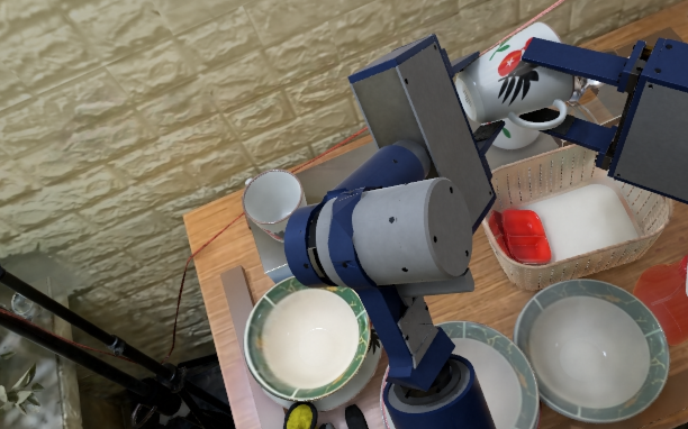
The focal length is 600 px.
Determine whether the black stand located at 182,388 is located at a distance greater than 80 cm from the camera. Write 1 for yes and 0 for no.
1
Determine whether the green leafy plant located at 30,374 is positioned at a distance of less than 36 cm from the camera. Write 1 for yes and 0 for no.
0
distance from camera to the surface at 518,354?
71.5 cm
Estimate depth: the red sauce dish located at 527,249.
85.4 cm
